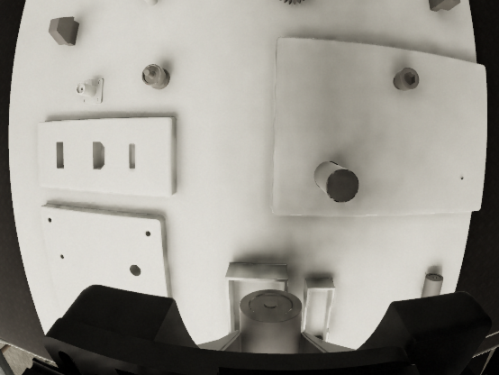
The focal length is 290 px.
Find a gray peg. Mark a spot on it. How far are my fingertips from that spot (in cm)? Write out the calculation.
Where the fingertips would meet: at (268, 337), depth ~ 13.8 cm
Gray peg: at (345, 187), depth ~ 13.0 cm
Forward = object depth - fingertip depth = 13.0 - 13.8 = -0.8 cm
Right of the fingertips ~ 3.6 cm
Down from the fingertips ~ -8.4 cm
Straight-line distance = sqrt(forward**2 + right**2 + down**2) = sqrt((-0.8)**2 + 3.6**2 + (-8.4)**2) = 9.2 cm
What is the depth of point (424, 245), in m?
0.184
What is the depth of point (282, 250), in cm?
18.3
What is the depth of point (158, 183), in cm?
17.1
